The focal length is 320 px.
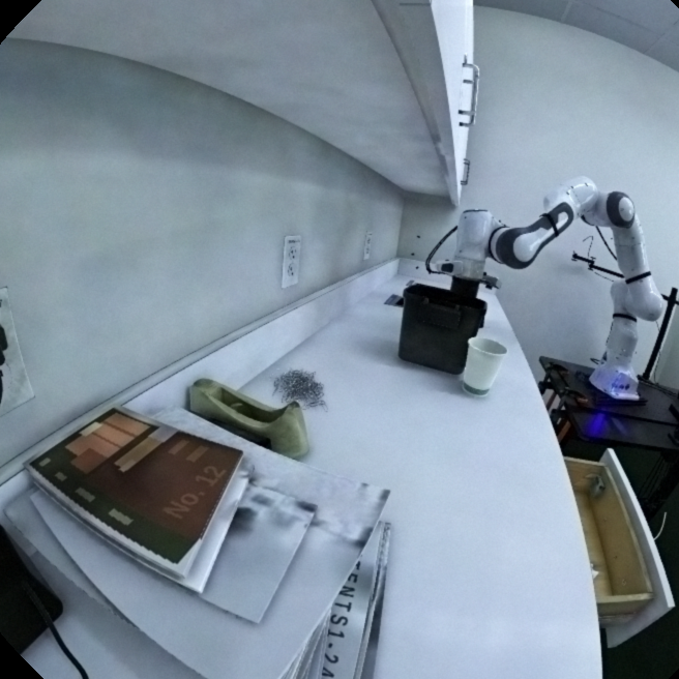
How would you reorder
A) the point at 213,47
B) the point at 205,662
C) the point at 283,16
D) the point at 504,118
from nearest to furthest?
the point at 205,662
the point at 283,16
the point at 213,47
the point at 504,118

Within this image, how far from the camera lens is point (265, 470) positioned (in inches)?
10.89

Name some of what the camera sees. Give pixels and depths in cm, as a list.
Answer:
- robot desk (646,418): 70.0 cm
- white paper cup (480,370): 58.5 cm
- black landfill bin (459,318): 62.3 cm
- booklet (129,473): 21.9 cm
- folded newspaper (31,493): 18.0 cm

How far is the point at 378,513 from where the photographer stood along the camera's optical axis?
0.239 m

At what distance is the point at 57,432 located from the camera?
24.6 cm

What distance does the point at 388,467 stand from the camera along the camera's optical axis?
417 mm

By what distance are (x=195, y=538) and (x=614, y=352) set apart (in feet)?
3.875

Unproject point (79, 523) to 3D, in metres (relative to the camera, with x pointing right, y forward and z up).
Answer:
(-0.223, 0.174, -0.154)

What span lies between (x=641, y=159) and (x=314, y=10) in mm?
2130

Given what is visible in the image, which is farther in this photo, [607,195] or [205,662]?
[607,195]

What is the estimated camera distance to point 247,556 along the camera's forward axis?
18.7cm

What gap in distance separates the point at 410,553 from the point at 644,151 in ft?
7.496

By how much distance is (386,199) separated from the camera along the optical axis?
1.335 meters

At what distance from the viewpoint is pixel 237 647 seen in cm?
12.2

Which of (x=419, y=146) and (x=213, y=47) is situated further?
(x=419, y=146)

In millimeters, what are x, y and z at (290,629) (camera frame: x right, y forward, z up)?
(-34, 140, -183)

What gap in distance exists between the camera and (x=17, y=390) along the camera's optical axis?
196 millimetres

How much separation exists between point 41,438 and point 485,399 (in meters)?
0.736
